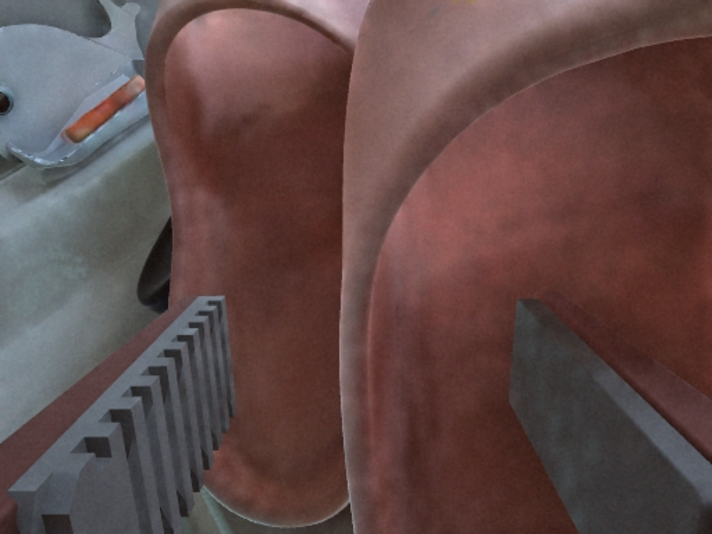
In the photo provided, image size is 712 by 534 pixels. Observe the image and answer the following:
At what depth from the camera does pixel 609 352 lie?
0.052 meters

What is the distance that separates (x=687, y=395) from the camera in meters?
0.043

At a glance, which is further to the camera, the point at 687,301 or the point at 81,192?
the point at 81,192

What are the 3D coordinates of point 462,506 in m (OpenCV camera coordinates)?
(0.023, 0.052, 0.101)

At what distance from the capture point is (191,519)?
0.203 m

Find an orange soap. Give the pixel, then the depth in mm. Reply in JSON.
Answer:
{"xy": [103, 109], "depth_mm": 338}

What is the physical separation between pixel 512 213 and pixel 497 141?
0.025 meters

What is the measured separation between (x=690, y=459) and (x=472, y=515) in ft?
0.244

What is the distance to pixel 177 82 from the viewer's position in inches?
7.30

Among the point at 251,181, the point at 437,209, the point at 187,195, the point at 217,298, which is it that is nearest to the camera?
the point at 217,298

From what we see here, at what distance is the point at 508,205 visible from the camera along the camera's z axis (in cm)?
12.3

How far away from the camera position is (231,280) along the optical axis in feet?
0.567

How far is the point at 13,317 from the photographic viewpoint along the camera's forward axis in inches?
11.90

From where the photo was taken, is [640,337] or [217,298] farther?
[640,337]

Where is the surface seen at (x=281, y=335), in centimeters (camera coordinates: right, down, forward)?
(-2.6, 2.4, 16.4)

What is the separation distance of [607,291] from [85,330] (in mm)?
289

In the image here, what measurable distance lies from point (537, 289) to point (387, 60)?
0.062 meters

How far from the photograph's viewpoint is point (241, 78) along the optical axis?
0.218 m
